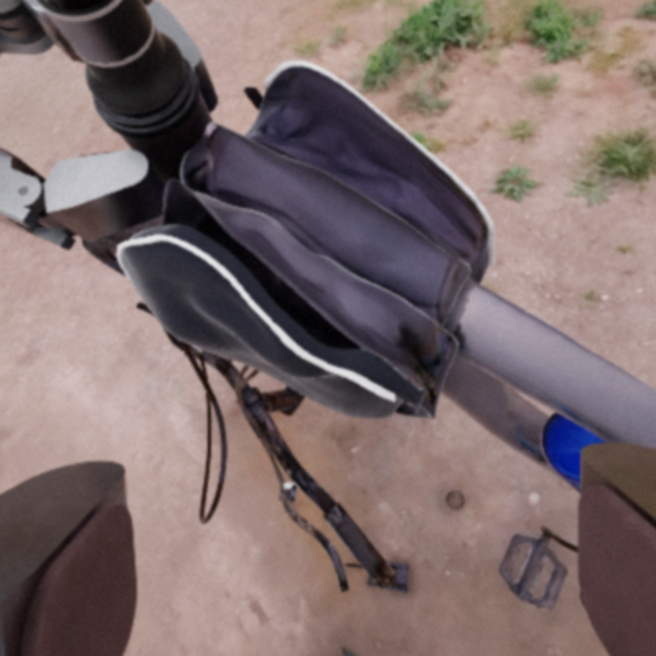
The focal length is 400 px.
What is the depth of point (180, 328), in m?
0.23
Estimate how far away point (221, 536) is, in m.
0.94
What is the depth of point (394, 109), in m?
1.41
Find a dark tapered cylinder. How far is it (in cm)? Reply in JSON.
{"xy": [165, 73], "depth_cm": 18.1}
